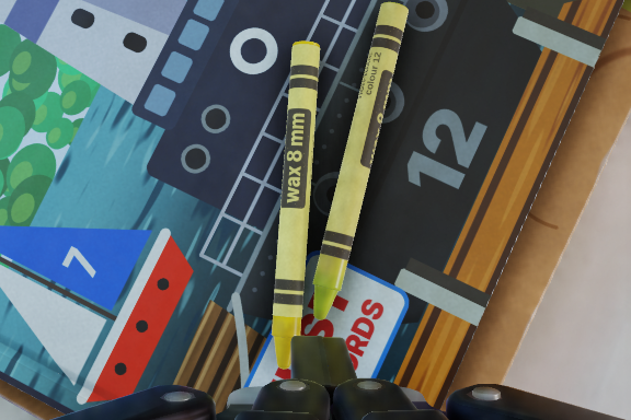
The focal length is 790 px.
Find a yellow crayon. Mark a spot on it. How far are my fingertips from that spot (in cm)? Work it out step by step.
Where the fingertips would meet: at (318, 383), depth: about 17.7 cm
Yellow crayon: at (289, 207), depth: about 21.8 cm
Ahead = object depth - fingertip depth = 21.8 - 17.7 = 4.1 cm
Right of the fingertips: about -0.6 cm
Down from the fingertips: about -3.7 cm
Straight-line distance = sqrt(ahead^2 + right^2 + down^2) = sqrt(4.1^2 + (-0.6)^2 + (-3.7)^2) = 5.6 cm
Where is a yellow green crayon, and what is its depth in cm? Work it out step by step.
Location: (350, 211)
Edge pixels: (318, 319), (396, 3)
Apparent size = sqrt((396 - 318)^2 + (319 - 3)^2) = 325 px
True size: about 9.1 cm
Distance = focal length * true size / apparent size = 790 * 9.1 / 325 = 22.1 cm
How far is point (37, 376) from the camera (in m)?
0.223
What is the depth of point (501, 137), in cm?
22.4
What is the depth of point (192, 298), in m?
0.223
